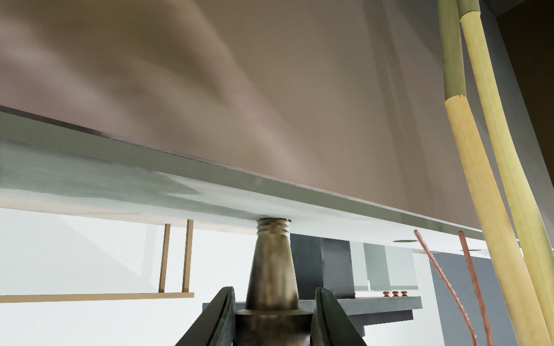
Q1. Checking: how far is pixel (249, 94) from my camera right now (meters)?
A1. 0.075 m

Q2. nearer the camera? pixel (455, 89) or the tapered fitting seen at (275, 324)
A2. the tapered fitting seen at (275, 324)

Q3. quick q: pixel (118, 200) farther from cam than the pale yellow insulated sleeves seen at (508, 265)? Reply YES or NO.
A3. NO

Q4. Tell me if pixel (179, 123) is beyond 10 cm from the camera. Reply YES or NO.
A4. NO

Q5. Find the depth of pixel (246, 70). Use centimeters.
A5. 7.7 cm

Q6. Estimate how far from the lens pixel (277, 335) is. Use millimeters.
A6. 80 mm

